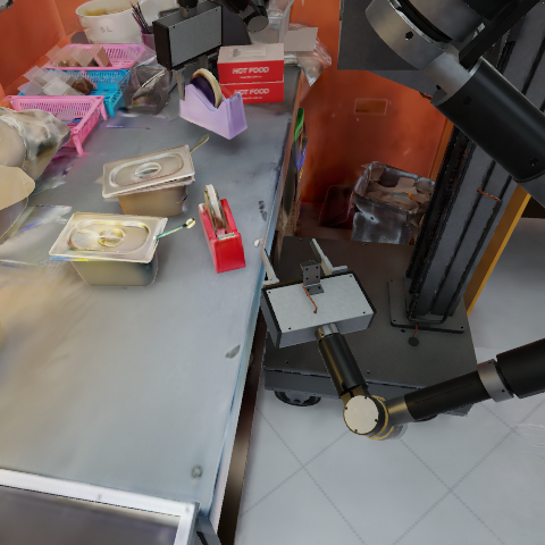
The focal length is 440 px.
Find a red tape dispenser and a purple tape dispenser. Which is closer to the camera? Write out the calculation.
Red tape dispenser: pixel (220, 245), depth ≈ 77.4 cm
Purple tape dispenser: pixel (229, 111), depth ≈ 94.2 cm
Depths: 77.4 < 94.2
Closer: red tape dispenser
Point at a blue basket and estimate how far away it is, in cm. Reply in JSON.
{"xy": [109, 100], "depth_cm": 121.8}
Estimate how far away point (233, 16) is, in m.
1.343
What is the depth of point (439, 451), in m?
1.341
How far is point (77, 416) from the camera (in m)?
0.644
